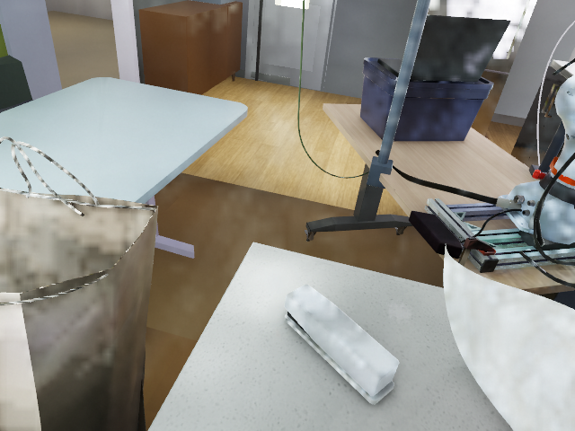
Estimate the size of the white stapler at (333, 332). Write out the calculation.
Real size ≈ 17.1 cm
Edge pixels: (291, 291), (392, 389)
Size in the image = √((392 - 291)² + (389 - 291)²) = 141 px
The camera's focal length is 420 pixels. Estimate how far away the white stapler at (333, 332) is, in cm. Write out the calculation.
Distance from the camera = focal length × real size / size in the image = 420 × 17.1 / 141 = 50.9 cm
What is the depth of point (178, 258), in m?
2.064
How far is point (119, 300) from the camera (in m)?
0.505
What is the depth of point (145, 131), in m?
1.487
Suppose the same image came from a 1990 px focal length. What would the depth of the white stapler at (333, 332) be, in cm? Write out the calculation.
Distance from the camera = focal length × real size / size in the image = 1990 × 17.1 / 141 = 241.3 cm
